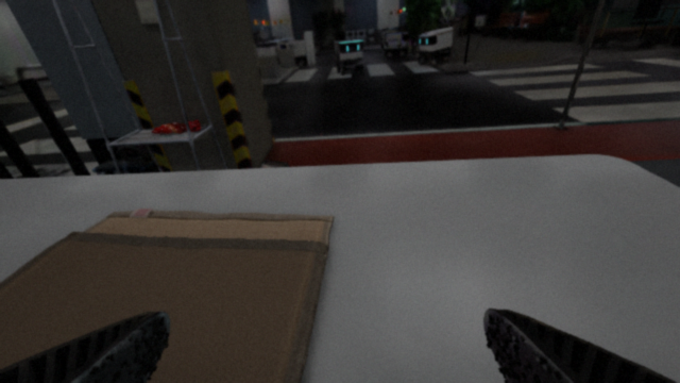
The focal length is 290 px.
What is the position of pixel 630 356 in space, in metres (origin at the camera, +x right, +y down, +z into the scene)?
(0.206, 0.117, 0.203)

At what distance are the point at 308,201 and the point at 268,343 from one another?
21.4 centimetres

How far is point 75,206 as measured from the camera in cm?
44.2

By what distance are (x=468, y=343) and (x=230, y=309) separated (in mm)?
197

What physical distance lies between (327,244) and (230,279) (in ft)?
0.348

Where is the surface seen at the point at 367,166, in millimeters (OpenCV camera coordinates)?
(47, -43, 493)

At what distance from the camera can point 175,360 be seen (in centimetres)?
21.5

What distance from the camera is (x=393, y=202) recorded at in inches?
15.41

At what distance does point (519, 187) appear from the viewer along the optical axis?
1.318 feet

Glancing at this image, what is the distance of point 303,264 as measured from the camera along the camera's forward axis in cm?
28.8

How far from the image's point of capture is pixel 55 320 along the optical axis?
25.3 centimetres

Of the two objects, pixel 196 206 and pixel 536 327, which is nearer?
pixel 536 327

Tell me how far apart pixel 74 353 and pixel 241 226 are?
0.308 m

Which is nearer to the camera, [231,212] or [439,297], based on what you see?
[439,297]

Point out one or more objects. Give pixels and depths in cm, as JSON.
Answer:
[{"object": "rack", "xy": [190, 136], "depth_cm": 172.2}]

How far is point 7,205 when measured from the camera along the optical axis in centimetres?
46.0

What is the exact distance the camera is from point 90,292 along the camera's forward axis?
279 millimetres

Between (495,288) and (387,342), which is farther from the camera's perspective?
(495,288)
